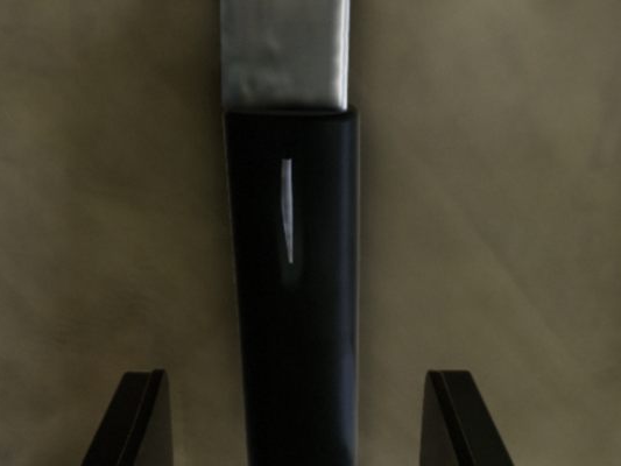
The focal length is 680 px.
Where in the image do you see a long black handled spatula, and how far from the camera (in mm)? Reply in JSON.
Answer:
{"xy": [268, 184], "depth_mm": 130}

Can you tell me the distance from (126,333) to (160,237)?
3.5 cm

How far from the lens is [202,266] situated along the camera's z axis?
0.542 feet

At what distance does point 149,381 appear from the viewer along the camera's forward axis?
104 millimetres

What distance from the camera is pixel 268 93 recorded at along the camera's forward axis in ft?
0.42

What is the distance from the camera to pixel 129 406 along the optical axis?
3.88 inches

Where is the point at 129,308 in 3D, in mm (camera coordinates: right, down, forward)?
(-47, 20, 177)

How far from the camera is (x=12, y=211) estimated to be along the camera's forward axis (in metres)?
0.17

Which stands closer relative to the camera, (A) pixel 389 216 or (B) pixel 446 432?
(B) pixel 446 432

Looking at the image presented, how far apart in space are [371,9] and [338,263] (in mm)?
49

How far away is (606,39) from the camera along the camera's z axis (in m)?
0.12

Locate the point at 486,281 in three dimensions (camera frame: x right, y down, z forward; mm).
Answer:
(39, 11, 151)

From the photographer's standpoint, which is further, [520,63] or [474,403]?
[520,63]

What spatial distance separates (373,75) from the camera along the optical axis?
0.13 meters

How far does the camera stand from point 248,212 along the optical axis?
13.4cm

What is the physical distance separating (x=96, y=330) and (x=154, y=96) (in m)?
0.07

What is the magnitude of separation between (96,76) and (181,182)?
0.095ft

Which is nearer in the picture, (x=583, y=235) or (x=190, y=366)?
(x=583, y=235)
